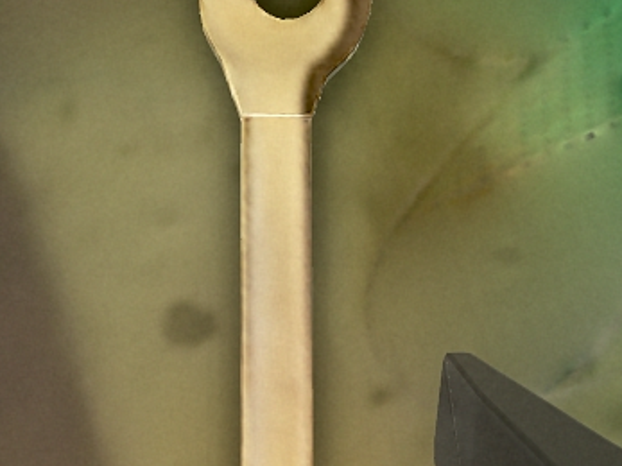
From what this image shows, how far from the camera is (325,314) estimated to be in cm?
21.0

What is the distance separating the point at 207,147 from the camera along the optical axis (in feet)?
0.694

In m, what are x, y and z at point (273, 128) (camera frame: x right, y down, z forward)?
(-0.007, -0.020, 0.206)

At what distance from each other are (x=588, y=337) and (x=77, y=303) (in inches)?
3.80

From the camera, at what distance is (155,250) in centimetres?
20.9

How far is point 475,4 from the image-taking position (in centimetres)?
21.7

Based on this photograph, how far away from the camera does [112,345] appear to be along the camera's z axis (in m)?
0.207

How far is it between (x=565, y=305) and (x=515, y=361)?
0.014 metres

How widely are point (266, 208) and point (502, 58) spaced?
2.16 inches

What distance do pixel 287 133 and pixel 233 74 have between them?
0.015 metres

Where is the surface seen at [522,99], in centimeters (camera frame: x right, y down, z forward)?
(4.0, -2.6, 21.6)

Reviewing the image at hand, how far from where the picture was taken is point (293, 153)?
0.676ft

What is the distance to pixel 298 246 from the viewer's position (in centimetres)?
20.5

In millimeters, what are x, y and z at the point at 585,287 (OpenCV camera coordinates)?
(52, 10, 213)

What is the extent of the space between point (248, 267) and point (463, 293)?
41 millimetres

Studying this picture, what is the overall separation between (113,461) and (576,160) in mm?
105

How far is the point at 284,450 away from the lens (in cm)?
20.2

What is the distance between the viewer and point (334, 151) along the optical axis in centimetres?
21.3
